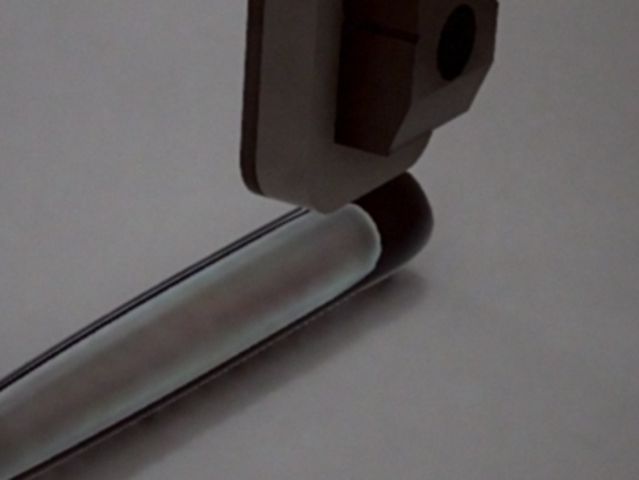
the razor handle at (237, 307) camera distance: 30.7 centimeters
distance camera to pixel (439, 40): 26.2 centimeters
pixel (352, 226) distance from viewpoint: 32.4 centimeters
range to pixel (603, 111): 38.6 centimeters
range to pixel (586, 182): 36.4 centimeters
3D distance between pixel (106, 68) and the razor handle at (237, 307): 9.3 centimeters
range to pixel (220, 242): 34.3 centimeters
